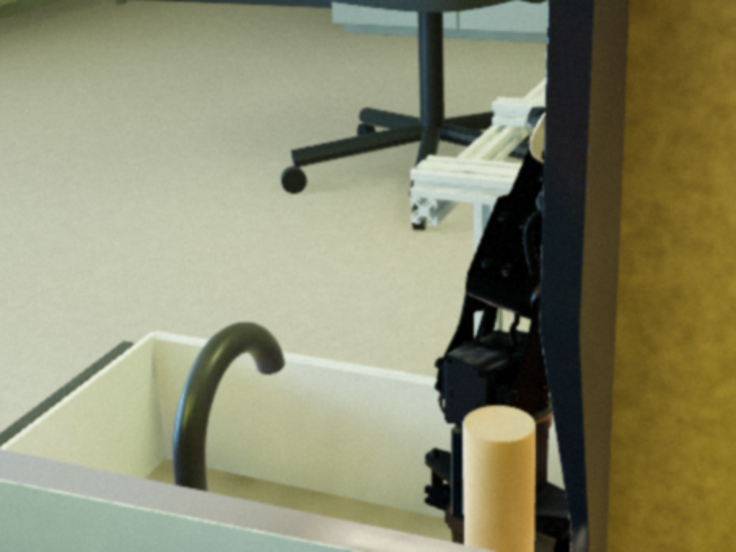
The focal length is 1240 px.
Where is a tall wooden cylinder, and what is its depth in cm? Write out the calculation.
Pixel: (500, 440)
Edge pixels: (464, 478), (535, 478)
Span in pixels = 535 - 464 = 71 px
Real span ~ 2.9 cm
Depth = focal length * real span / span in pixels = 1240 * 2.9 / 71 = 50.6 cm
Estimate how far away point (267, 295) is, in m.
2.189
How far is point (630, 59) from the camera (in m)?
0.367
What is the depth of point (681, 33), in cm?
35.8
